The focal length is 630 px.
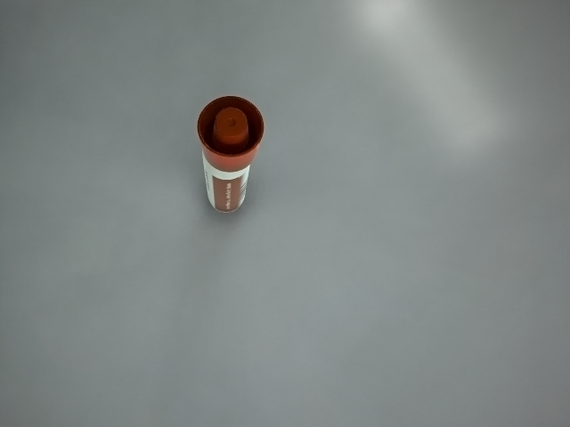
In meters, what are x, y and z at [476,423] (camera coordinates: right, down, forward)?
(0.089, 0.098, 0.291)

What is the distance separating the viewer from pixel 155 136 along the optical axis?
0.974ft

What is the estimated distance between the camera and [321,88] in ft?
1.014

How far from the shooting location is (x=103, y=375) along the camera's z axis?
0.911 feet

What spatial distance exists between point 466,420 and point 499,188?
113 millimetres

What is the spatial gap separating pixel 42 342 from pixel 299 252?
0.401 ft

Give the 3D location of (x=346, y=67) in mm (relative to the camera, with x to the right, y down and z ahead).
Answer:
(31, -73, 312)

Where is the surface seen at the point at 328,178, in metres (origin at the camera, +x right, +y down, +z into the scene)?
(0.021, -0.017, 0.302)

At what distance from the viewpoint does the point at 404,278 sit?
29.8 centimetres

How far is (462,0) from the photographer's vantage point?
32.4 cm

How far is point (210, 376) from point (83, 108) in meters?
0.139

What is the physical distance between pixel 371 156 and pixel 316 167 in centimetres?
2.8

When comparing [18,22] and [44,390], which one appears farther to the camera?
[18,22]

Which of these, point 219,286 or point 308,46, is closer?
point 219,286

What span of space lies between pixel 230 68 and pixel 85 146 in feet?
0.258

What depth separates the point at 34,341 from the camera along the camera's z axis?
0.910 feet

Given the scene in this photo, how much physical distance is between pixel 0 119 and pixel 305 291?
0.534 feet

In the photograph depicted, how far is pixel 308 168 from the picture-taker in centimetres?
30.2

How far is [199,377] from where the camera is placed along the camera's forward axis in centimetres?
28.2

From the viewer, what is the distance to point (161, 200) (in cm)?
29.3
